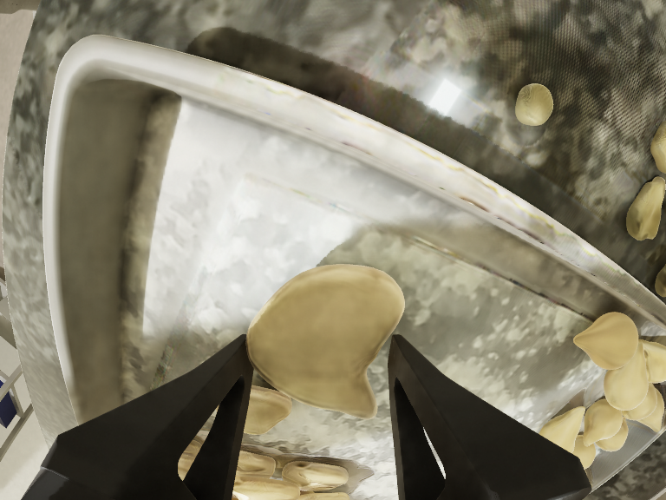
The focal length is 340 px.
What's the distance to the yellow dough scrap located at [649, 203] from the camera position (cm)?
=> 10.1
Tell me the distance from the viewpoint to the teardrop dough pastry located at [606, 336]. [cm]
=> 12.0
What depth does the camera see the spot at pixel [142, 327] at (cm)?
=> 14.3
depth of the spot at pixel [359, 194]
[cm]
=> 11.3
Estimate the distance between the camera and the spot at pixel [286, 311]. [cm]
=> 9.3
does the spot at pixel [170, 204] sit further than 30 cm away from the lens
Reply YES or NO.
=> NO.
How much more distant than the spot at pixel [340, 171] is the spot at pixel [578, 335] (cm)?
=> 2.1
